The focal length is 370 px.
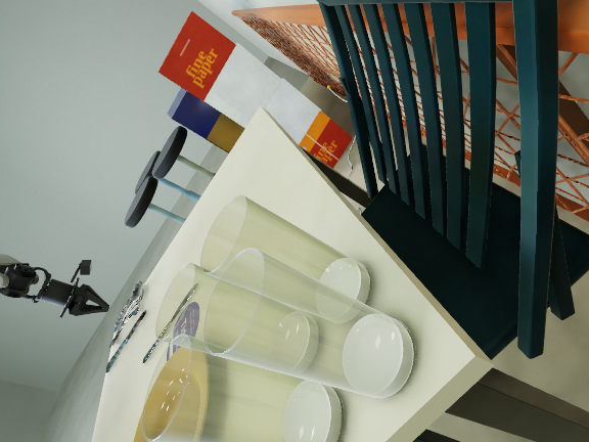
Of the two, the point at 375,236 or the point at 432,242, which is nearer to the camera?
the point at 375,236

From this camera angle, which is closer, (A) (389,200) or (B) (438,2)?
(B) (438,2)

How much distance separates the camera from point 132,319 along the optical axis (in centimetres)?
100.7

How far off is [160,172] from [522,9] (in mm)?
1994

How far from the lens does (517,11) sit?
0.290 meters

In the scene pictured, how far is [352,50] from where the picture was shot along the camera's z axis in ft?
2.227

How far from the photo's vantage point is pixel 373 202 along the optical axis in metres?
0.889

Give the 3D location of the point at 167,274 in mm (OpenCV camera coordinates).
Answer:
(-322, 135, 926)

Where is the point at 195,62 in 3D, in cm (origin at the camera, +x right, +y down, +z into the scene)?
(-42.3, -67.5, 157.2)

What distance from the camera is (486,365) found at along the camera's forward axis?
0.851ft

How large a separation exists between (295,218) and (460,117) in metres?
0.246

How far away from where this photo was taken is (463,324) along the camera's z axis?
23.01 inches

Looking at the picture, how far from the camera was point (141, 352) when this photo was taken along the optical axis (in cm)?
81.8

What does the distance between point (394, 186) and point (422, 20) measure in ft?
1.209

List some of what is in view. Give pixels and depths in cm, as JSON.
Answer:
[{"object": "clear glass", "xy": [376, 355], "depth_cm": 25.7}, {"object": "dark green slatted chair", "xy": [435, 200], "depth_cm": 60.7}, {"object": "red paper box", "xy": [194, 44], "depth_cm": 154.6}, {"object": "bar stool", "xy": [161, 170], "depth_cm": 203.6}]

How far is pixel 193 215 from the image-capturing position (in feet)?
3.183

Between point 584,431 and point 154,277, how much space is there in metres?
0.924

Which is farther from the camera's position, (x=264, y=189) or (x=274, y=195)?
(x=264, y=189)
